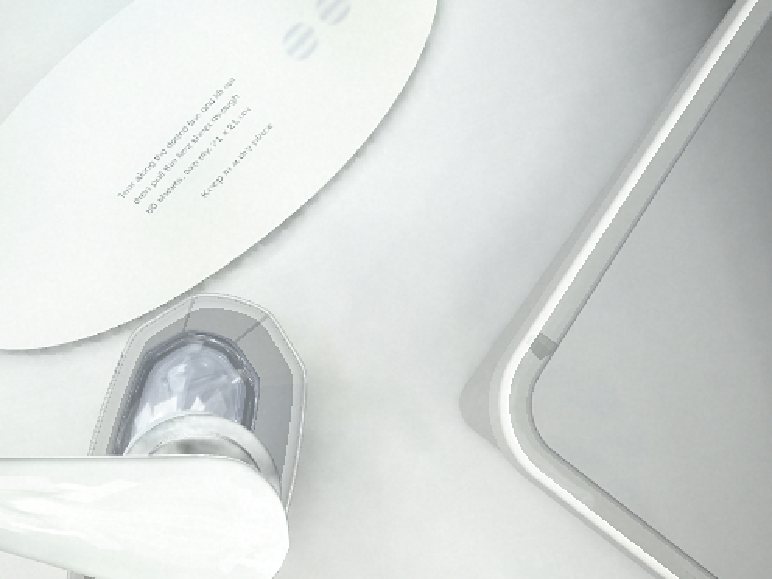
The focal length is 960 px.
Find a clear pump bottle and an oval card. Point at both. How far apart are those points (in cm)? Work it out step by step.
Clear pump bottle: pixel (181, 567), depth ≈ 11.4 cm
Oval card: pixel (45, 212), depth ≈ 28.6 cm
Offset across the image ≈ 8.4 cm
Depth offset = 28.6 − 11.4 = 17.2 cm
Distance = √(offset across the image² + depth offset²) = √(8.4² + 17.2²) = 19.1 cm
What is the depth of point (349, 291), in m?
0.301
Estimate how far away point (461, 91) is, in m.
0.315
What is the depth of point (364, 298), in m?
0.301
